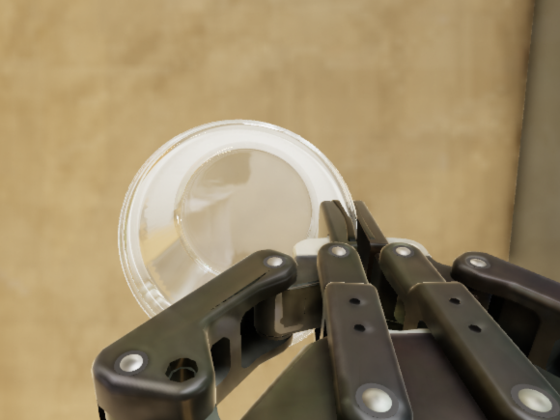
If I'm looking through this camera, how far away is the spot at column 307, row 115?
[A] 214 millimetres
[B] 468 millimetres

A

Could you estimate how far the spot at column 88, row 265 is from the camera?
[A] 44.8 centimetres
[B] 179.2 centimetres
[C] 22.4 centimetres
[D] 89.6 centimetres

C

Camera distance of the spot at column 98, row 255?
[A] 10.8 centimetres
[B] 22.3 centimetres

B

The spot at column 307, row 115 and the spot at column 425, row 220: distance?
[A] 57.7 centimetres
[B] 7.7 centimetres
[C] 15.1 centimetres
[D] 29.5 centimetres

B

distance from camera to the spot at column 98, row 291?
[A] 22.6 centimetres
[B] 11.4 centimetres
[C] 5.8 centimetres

A

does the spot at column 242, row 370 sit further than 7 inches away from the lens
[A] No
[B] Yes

A

